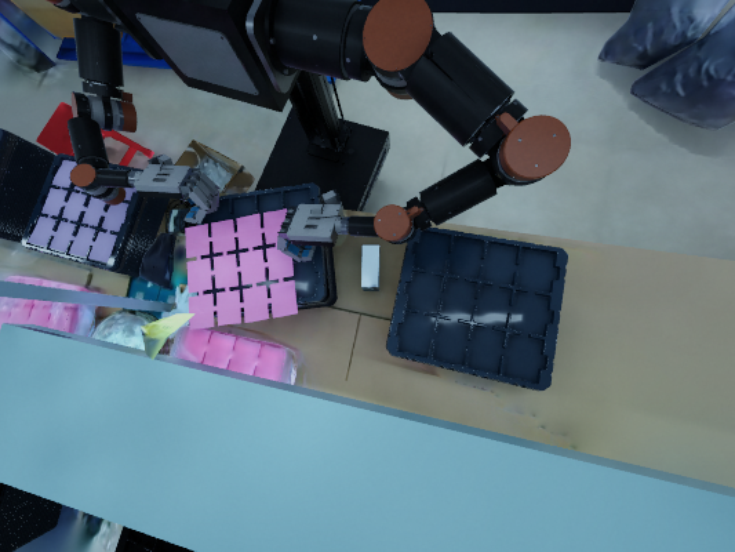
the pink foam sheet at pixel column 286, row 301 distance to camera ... 900 millimeters.
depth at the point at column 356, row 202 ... 1507 millimeters.
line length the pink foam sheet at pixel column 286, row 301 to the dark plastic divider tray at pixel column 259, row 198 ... 327 millimeters.
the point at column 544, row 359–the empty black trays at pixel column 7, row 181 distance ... 1708 millimeters.
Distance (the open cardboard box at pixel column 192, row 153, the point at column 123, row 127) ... 548 millimeters.
